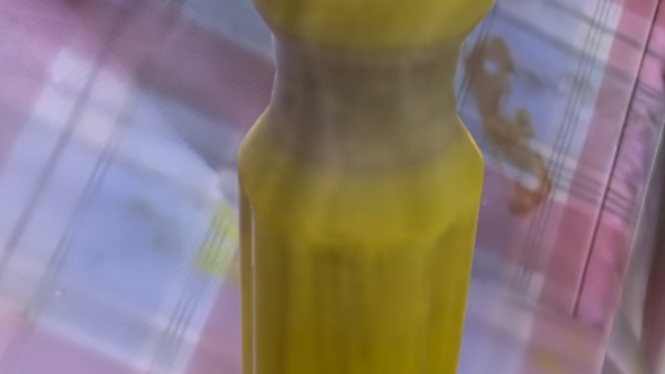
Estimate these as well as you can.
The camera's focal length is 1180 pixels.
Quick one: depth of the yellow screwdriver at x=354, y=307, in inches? Estimated at 3.6in.
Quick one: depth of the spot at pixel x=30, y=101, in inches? Estimated at 13.8in.
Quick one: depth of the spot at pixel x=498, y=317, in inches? Estimated at 15.3in.
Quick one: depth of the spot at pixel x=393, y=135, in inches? Estimated at 3.3in.
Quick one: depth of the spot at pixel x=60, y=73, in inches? Estimated at 14.0in.
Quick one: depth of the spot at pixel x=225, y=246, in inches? Estimated at 14.2in.
